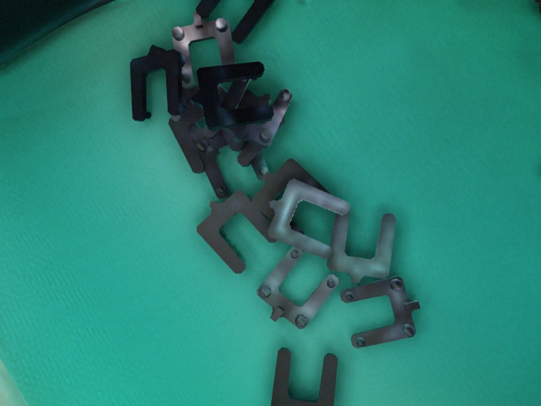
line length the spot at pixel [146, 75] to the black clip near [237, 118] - 4.5 cm
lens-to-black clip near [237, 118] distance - 18.6 cm
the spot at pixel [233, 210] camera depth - 20.2 cm
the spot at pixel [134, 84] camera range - 20.7 cm
